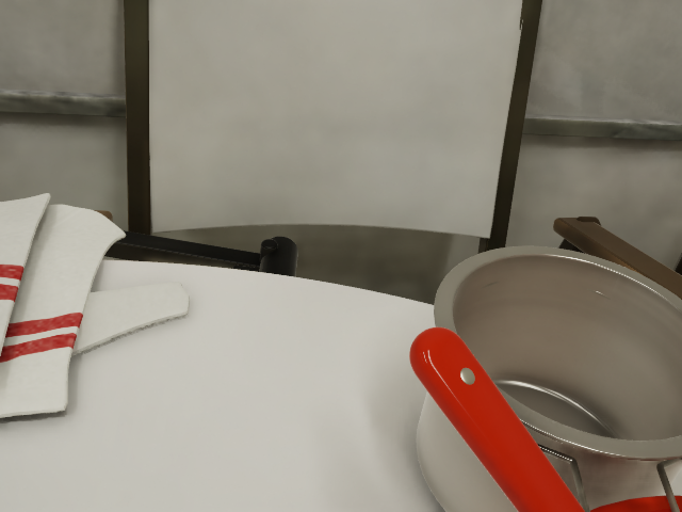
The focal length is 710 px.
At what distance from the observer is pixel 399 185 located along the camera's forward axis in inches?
32.67

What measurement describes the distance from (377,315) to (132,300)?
0.112m

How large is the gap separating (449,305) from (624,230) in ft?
3.145

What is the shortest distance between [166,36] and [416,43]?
26.9cm

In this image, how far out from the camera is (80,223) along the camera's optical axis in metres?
0.365

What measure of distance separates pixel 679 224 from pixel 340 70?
25.35 inches

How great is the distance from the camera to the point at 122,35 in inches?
31.42

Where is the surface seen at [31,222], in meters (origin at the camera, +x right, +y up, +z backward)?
(-0.149, 0.016, -0.340)

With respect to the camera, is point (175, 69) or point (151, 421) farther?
point (175, 69)

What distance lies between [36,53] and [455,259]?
636 mm

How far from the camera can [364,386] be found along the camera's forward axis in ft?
0.967

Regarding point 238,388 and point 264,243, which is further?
point 264,243

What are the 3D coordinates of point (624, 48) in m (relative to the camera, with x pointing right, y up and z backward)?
(0.364, 0.266, -0.906)

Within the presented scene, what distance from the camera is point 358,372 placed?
30.1 cm

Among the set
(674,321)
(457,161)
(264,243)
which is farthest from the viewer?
(457,161)

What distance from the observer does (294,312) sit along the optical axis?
32.8cm

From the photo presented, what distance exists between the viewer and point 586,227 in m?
0.691

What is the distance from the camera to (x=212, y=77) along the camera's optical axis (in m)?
0.761

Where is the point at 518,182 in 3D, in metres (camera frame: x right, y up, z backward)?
(0.255, 0.105, -1.015)

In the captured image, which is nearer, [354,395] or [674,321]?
[674,321]

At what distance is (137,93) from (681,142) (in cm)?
75.5

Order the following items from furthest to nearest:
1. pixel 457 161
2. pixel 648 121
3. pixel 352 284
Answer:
pixel 352 284
pixel 648 121
pixel 457 161

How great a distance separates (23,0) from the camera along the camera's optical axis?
0.760 metres
